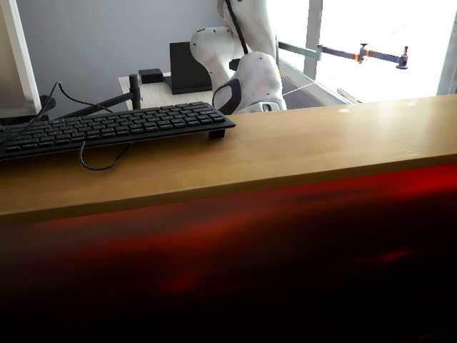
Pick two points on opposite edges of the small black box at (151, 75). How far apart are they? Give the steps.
True size: about 12.9 cm
Edge pixels: (139, 77), (163, 74)
Apparent size = sqrt((163 - 139)^2 + (77 - 74)^2) = 24 px
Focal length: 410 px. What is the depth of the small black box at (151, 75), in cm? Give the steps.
Distance = focal length * true size / apparent size = 410 * 12.9 / 24 = 220.4 cm
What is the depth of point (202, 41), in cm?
129.1
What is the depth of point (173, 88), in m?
2.065
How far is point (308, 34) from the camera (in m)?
2.053
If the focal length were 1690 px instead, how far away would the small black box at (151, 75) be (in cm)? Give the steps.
Distance = focal length * true size / apparent size = 1690 * 12.9 / 24 = 908.4 cm
